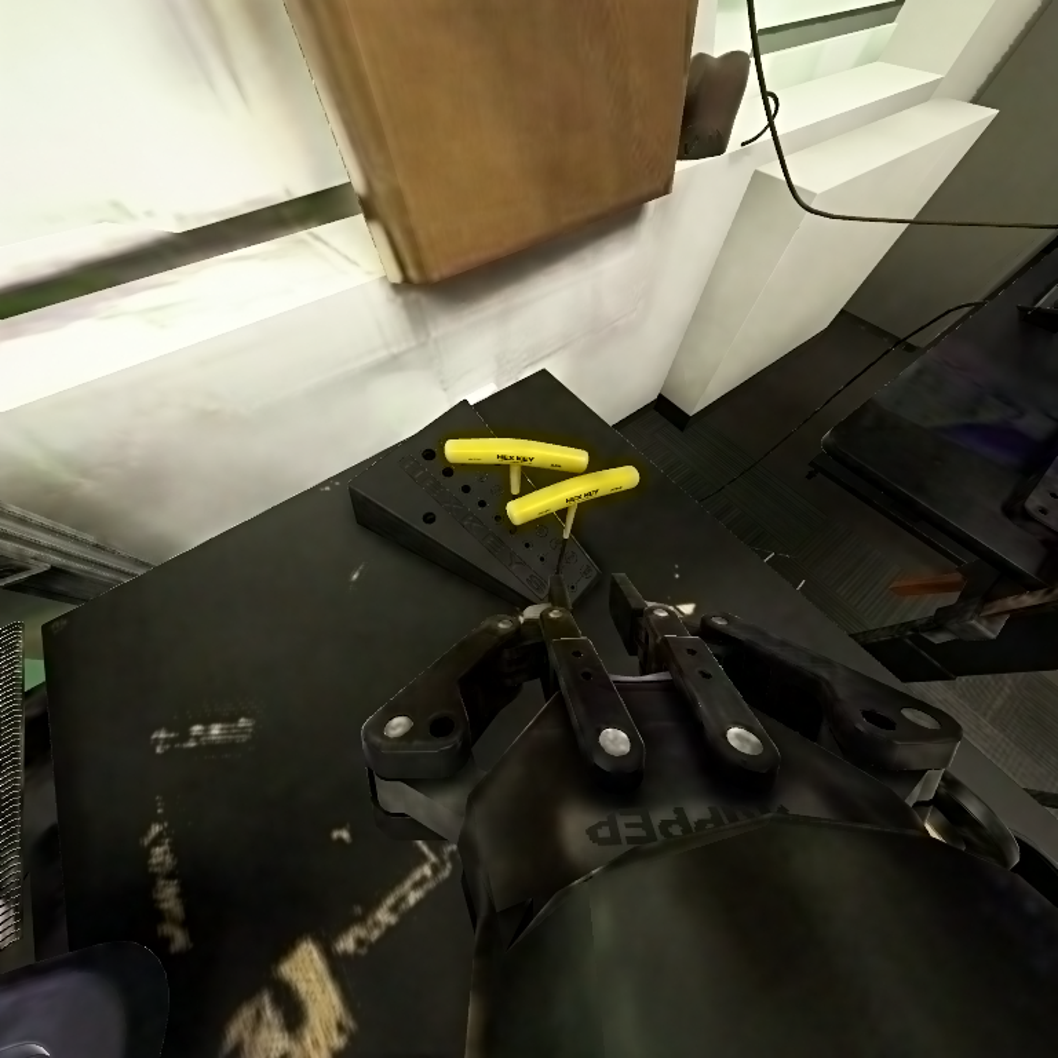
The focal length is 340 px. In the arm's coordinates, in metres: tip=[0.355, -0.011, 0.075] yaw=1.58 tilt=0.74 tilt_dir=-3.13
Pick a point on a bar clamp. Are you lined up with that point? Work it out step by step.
Bar clamp: pixel (976, 617)
Spot straight below the gripper: (565, 630)
Offset right in the picture ≈ 0.363 m
Offset up in the picture ≈ 0.012 m
Picture right, in the arm's axes = (cos(yaw), sin(yaw)) = (cos(1.58), sin(1.58)) = (-0.009, 1.000)
Picture up, in the arm's axes = (-sin(yaw), cos(yaw)) = (-1.000, -0.009)
Move = offset right × picture right + offset up × picture up = 0.363 × (-0.009, 1.000) + 0.012 × (-1.000, -0.009) = (-0.015, 0.363) m
Goal = tip + move = (0.355, -0.011) + (-0.015, 0.363) = (0.340, 0.352) m
Length of the move = √((-0.015)² + 0.363²) = 0.363 m
Lined up (within 0.02 m)? 0.363 ≥ 0.02, so no
